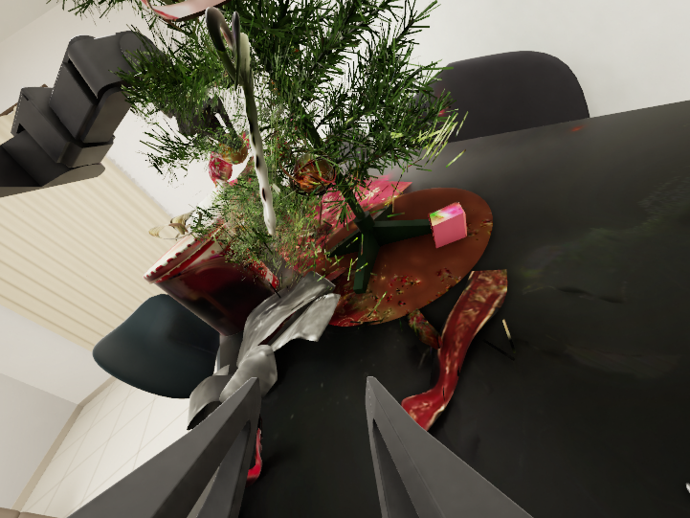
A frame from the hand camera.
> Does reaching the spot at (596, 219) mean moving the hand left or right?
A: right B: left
A
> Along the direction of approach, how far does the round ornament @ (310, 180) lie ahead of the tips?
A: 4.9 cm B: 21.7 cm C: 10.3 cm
C
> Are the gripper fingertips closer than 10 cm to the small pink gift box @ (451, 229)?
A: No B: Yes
A
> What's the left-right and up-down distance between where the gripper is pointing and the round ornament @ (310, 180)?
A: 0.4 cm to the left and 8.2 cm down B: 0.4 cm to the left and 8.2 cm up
B
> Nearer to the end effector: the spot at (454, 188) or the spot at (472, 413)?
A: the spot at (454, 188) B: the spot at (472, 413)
B
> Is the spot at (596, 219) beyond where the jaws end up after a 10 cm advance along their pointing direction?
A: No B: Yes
B
